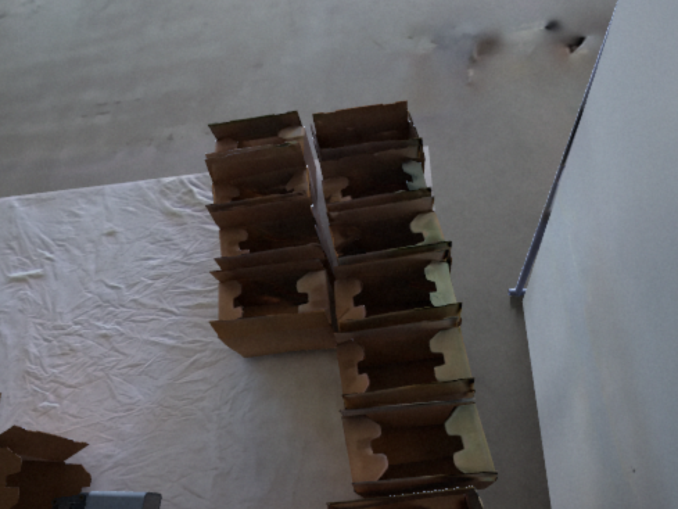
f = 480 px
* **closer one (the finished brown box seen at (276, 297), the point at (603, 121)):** The point at (603, 121).
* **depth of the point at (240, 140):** 1.036 metres.
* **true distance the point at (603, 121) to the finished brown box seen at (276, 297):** 0.641 metres.
